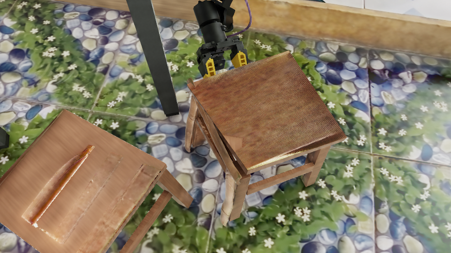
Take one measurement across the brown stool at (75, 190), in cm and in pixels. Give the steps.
Real span ≈ 27.5 cm
Edge pixels: (21, 154), (143, 236)
Apparent span = √((143 − 21)² + (236 − 154)²) = 147 px
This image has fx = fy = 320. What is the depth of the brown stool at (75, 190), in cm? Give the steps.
Distance from the camera = focal length × real span / apparent span = 320 × 27.5 / 147 = 59.9 cm
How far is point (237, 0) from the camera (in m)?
1.009
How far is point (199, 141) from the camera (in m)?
0.858
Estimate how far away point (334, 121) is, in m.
0.656
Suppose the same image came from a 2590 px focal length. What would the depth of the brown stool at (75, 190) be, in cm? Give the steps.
Distance from the camera = focal length × real span / apparent span = 2590 × 27.5 / 147 = 484.5 cm
